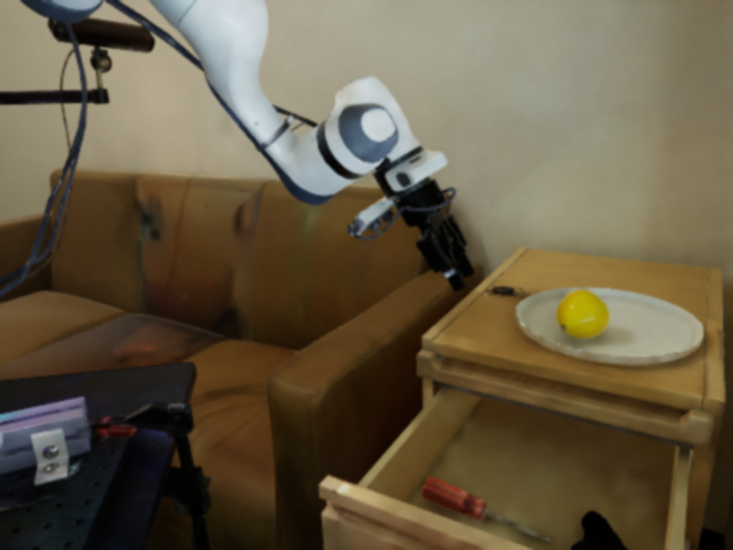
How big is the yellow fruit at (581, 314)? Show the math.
True span ≈ 7.1 cm
Endpoints: (564, 297), (600, 333)
Span in pixels = √((600 − 564)² + (333 − 297)²) = 51 px
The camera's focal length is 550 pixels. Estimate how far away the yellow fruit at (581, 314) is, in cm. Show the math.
Depth = focal length × true span / span in pixels = 550 × 7.1 / 51 = 76.6 cm
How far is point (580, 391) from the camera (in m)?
0.756
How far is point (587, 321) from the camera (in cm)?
78.2
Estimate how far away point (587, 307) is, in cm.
78.4
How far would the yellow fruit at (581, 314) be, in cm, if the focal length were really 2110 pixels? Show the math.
Depth = focal length × true span / span in pixels = 2110 × 7.1 / 51 = 293.7 cm
